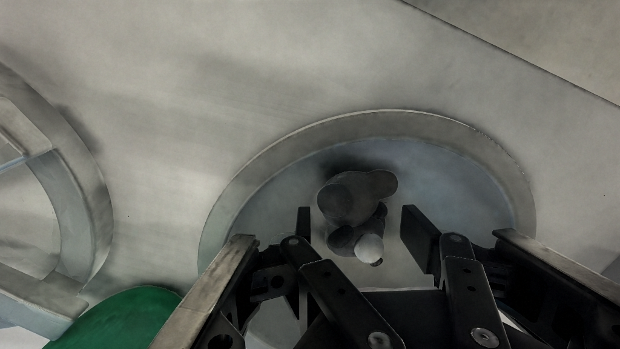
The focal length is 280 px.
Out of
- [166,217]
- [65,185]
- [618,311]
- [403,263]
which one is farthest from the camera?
[403,263]

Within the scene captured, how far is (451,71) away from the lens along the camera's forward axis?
104 mm

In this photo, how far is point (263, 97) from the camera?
0.103 m

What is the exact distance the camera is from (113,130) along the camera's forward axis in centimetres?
10.5

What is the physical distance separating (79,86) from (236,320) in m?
0.097

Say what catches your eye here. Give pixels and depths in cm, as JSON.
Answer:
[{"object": "small grey toy animal", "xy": [357, 193], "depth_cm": 16.0}]

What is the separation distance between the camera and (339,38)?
0.316ft

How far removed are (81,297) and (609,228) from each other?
26.4cm

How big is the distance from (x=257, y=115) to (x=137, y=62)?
0.140 feet

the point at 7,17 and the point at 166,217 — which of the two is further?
the point at 166,217

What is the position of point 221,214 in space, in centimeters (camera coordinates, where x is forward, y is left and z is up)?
(11.9, 3.7, -1.7)

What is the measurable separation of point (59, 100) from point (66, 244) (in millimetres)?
55

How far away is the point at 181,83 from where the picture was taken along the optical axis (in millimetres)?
99

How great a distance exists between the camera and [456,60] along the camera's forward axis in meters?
0.102

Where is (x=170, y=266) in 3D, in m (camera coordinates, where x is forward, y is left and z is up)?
(0.134, 0.066, -0.044)

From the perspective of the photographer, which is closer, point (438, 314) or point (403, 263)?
point (438, 314)

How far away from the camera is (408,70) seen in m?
0.102

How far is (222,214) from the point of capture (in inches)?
4.70
